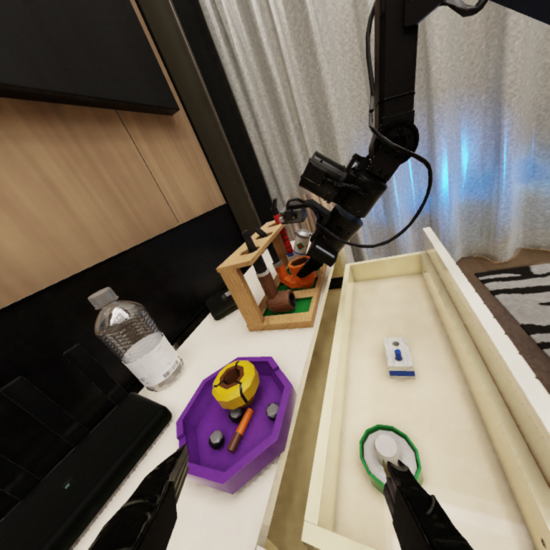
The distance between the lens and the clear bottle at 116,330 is 303 mm.
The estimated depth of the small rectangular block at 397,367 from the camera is 344 mm.
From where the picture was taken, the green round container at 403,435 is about 268 mm away.
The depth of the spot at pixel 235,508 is 194 mm.
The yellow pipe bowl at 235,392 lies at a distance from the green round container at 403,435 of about 216 mm.
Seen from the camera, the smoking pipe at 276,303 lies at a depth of 406 mm.
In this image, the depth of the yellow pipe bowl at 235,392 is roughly 243 mm.
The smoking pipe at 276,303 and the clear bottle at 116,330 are 249 mm apart.
